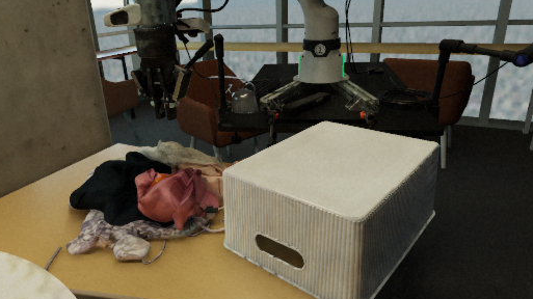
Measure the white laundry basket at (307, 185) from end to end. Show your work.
Real span ≈ 34.4 cm
Edges: (255, 153), (415, 242)
Span in pixels = √((415 − 255)² + (242 − 153)²) = 183 px
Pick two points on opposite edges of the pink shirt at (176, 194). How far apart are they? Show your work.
Real span ≈ 12.3 cm
Edges: (176, 171), (178, 229)
Span in pixels = √((178 − 176)² + (229 − 171)²) = 58 px
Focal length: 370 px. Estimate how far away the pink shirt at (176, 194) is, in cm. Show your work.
Depth = focal length × real span / span in pixels = 370 × 12.3 / 58 = 78.5 cm
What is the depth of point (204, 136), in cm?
236.4
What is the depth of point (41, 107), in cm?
103.7
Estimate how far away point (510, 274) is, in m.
1.616
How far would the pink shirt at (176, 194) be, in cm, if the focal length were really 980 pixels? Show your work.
Depth = focal length × real span / span in pixels = 980 × 12.3 / 58 = 207.8 cm
